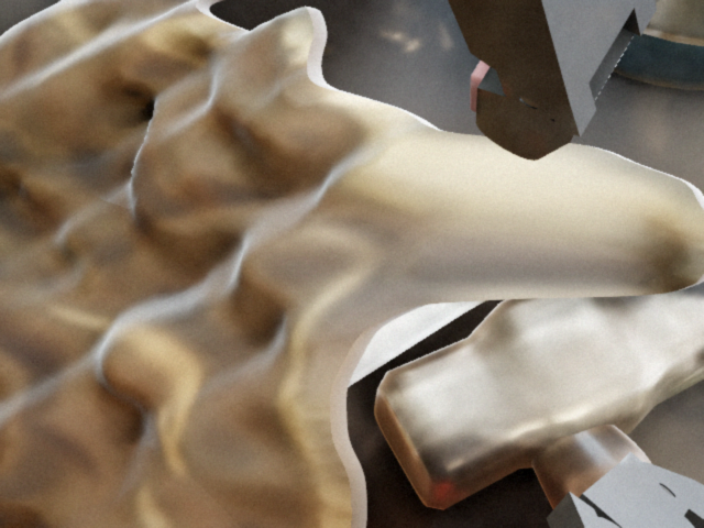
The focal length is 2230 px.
real distance the surface at 449,226 to the surface at 526,340	4.6 centimetres
lens-to-surface at 449,226 distance	47.7 centimetres
Euclidean distance the surface at 414,496 to the surface at 646,143	11.1 centimetres
the surface at 384,257 depth (from camera)	47.3 centimetres
the surface at 414,496 distance from viewpoint	52.7 centimetres
lens-to-surface at 526,340 distance	51.1 centimetres
depth at the surface at 42,487	47.3 centimetres
